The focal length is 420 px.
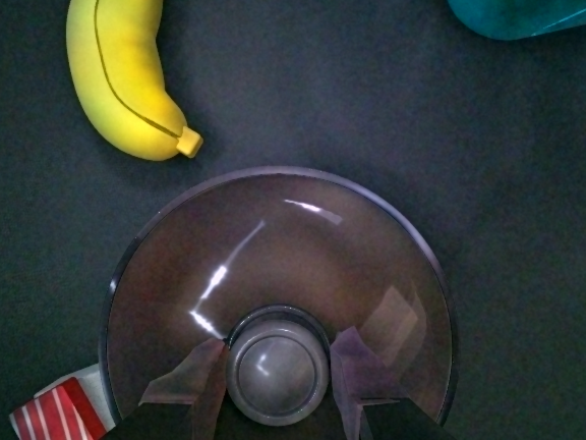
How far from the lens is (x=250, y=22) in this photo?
0.199m

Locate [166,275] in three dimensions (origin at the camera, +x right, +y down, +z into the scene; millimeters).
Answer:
(-39, 17, 129)

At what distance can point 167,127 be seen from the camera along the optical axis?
6.65 inches

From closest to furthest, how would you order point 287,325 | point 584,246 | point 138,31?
point 287,325 < point 138,31 < point 584,246

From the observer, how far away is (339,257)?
0.128 meters

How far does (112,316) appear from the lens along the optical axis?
0.134 m

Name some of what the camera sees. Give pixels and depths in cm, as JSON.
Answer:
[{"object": "yellow banana", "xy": [138, 93], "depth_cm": 16.5}]

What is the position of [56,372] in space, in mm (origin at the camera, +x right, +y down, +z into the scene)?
(-112, 72, 197)

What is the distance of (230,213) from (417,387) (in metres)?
0.079

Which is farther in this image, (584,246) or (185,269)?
(584,246)

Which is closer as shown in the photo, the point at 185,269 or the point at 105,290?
the point at 185,269

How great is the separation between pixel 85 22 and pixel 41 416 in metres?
0.154

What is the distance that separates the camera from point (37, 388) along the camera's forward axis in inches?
7.77

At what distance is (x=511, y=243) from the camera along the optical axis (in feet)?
0.645

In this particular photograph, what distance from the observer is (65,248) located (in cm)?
19.8

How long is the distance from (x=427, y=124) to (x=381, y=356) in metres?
0.118

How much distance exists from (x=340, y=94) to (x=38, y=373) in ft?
0.638

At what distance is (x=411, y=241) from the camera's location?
0.134 metres
